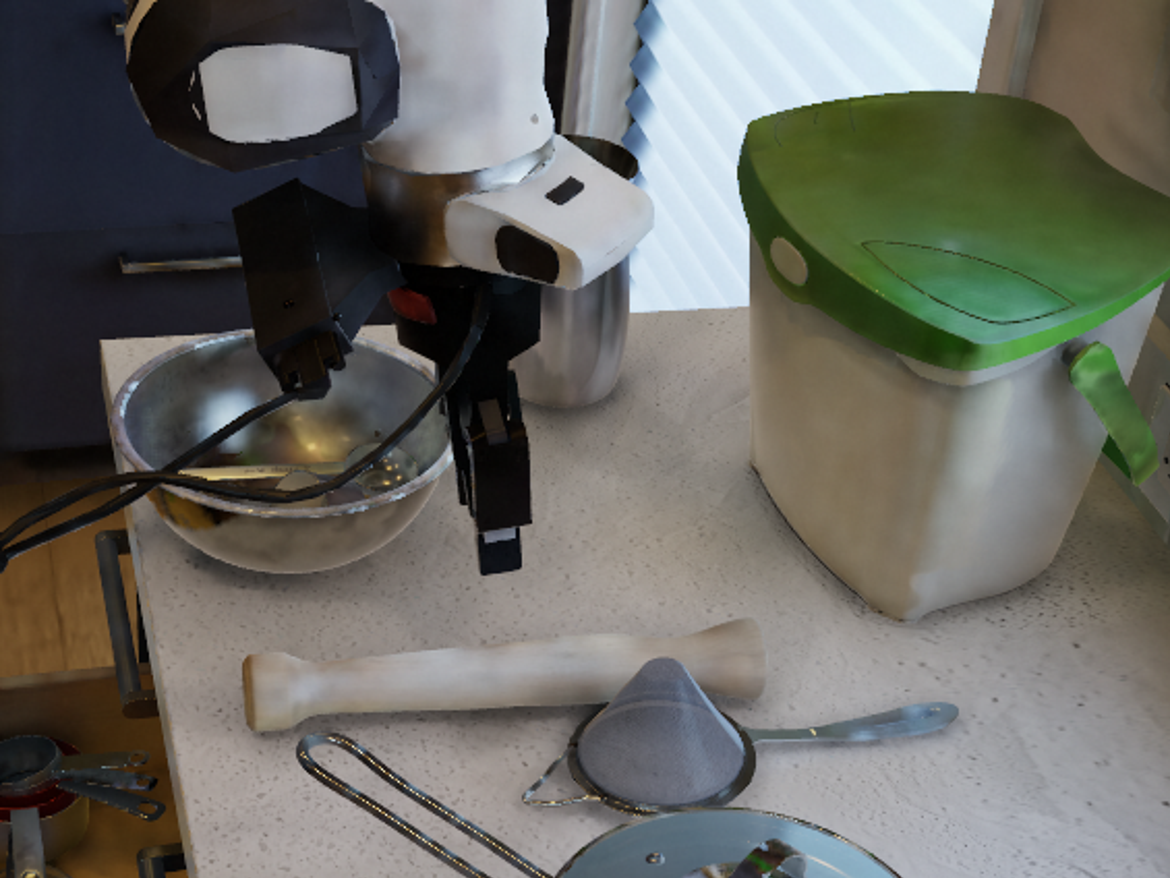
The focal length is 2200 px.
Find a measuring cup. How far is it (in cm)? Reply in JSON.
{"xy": [25, 752], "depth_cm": 150.5}
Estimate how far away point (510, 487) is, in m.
1.021
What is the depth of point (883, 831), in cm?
113.3
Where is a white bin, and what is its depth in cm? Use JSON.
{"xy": [978, 408], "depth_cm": 117.2}
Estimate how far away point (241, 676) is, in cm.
117.8
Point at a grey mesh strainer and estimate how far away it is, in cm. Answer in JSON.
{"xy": [663, 748], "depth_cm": 110.6}
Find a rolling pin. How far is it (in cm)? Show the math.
Position in the image: (738, 663)
Endpoints: (242, 691), (768, 657)
Apparent size = sqrt((768 - 242)^2 + (691 - 657)^2) = 527 px
Actual size: about 27.7 cm
Distance = focal length * actual size / apparent size = 2200 * 27.7 / 527 = 115.6 cm
